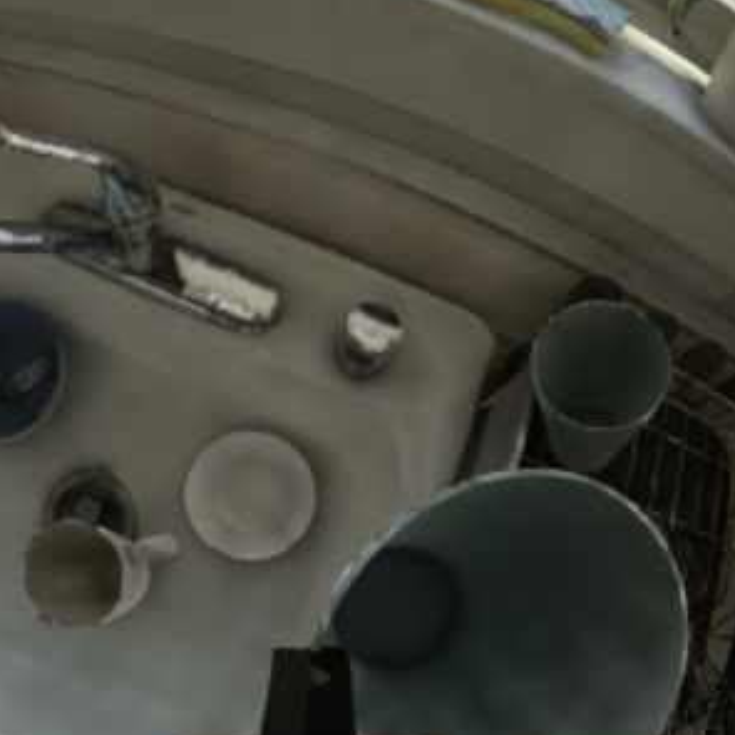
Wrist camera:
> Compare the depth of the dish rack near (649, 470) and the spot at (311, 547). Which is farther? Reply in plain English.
That would be the spot at (311, 547).
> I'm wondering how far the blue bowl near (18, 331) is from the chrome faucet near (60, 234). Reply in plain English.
approx 300 mm
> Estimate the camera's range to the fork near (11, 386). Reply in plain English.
It's roughly 504 mm from the lens.
